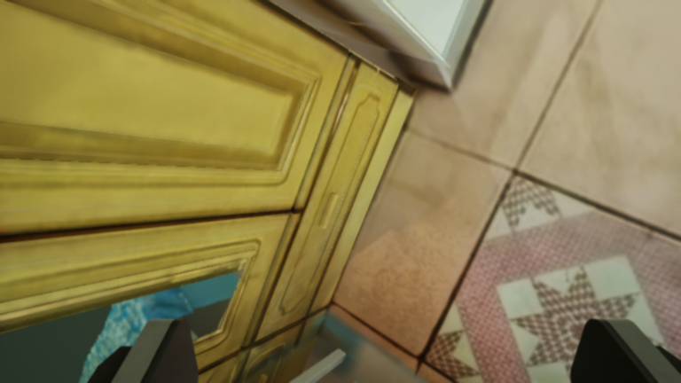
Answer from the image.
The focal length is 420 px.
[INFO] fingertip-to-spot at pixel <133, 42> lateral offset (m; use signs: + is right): -0.204
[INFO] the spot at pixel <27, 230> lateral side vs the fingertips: left
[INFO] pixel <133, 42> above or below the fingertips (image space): above
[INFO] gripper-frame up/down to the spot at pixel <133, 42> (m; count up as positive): 0.030
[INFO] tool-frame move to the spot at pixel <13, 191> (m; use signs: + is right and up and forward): (-0.294, -0.084, 0.255)
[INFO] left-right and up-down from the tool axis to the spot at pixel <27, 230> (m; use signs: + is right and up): (-0.300, -0.127)
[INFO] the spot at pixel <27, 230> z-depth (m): 0.389
